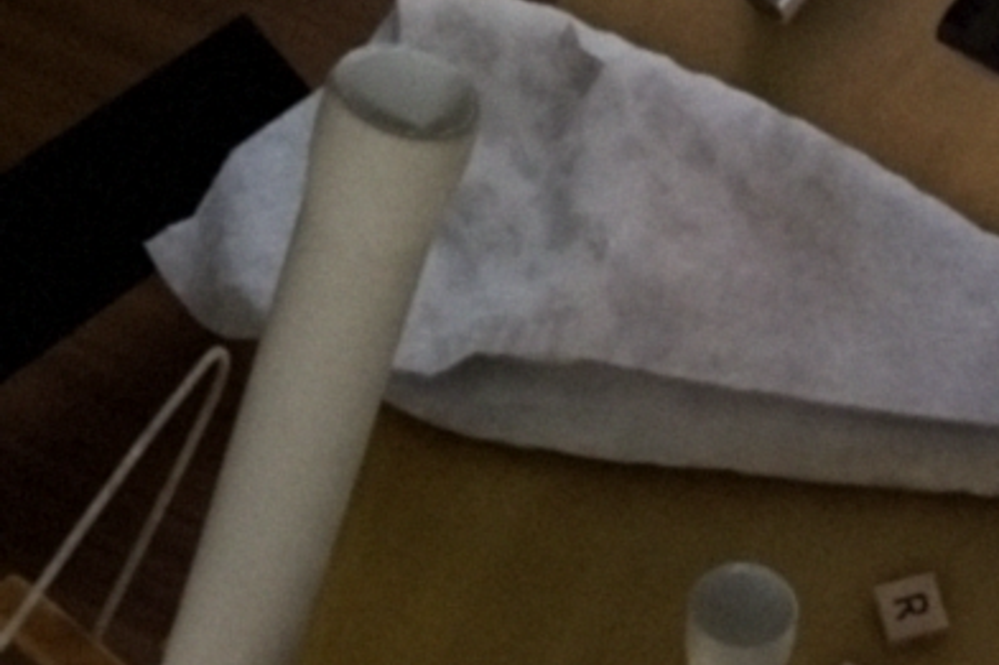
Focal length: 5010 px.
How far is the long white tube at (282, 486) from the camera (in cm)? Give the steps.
Physical size ≈ 1.5 cm
Endpoints: (221, 468), (346, 505)
Size in the image = √((346 - 221)² + (505 - 468)²) = 130 px
Depth = focal length · physical size / size in the image = 5010 · 1.5 / 130 = 57.8 cm
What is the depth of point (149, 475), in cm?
239.3
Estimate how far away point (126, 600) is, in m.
2.366
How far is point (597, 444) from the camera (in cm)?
157.0
